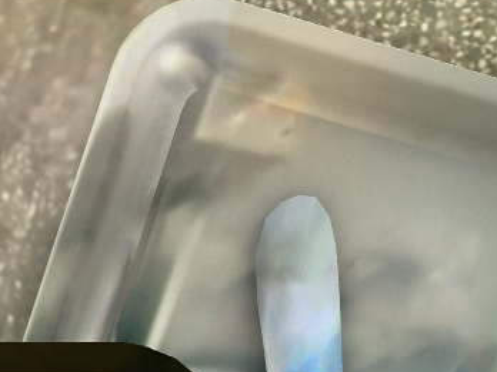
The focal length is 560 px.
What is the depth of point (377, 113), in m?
0.217
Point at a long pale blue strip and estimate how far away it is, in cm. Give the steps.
Pixel: (313, 355)
Edge pixels: (265, 358), (341, 354)
Size in the image = √((341 - 265)² + (358 - 354)²) = 76 px
True size ≈ 2.8 cm
Depth = focal length × true size / size in the image = 560 × 2.8 / 76 = 20.6 cm
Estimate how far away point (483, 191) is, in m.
0.218
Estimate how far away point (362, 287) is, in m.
0.217
